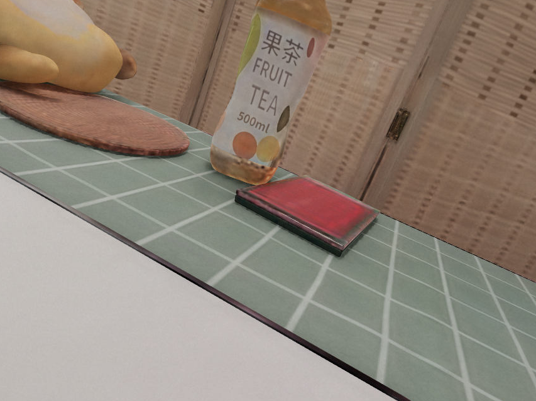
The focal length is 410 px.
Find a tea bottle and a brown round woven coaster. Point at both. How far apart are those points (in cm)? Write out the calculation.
Tea bottle: at (266, 100), depth ~ 31.0 cm
Brown round woven coaster: at (43, 109), depth ~ 29.5 cm
Gap across the image ~ 16.2 cm
Depth gap = 31.0 - 29.5 = 1.5 cm
Straight-line distance = sqrt(gap across the image**2 + depth gap**2) = sqrt(16.2**2 + 1.5**2) = 16.3 cm
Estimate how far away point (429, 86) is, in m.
0.651
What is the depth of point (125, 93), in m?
0.912
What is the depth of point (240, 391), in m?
0.118
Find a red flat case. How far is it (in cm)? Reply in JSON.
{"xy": [290, 203], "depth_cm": 29.5}
